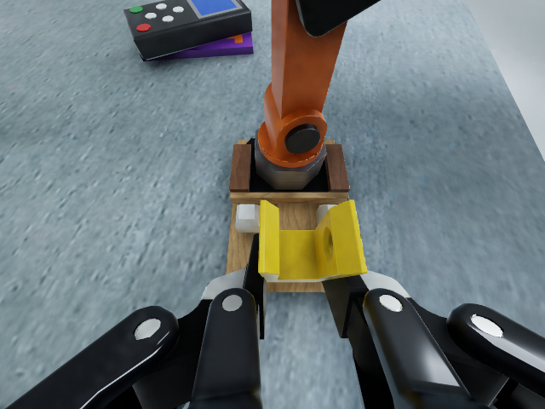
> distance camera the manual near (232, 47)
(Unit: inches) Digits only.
7.6
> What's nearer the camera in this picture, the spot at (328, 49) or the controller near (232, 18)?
spot at (328, 49)
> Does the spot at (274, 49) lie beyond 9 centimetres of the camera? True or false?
false
